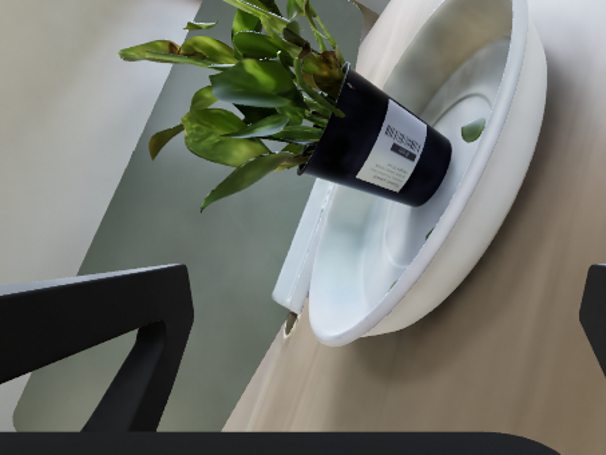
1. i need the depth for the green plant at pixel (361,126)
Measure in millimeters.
312
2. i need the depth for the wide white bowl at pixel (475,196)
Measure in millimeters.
213
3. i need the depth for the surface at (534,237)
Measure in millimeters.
215
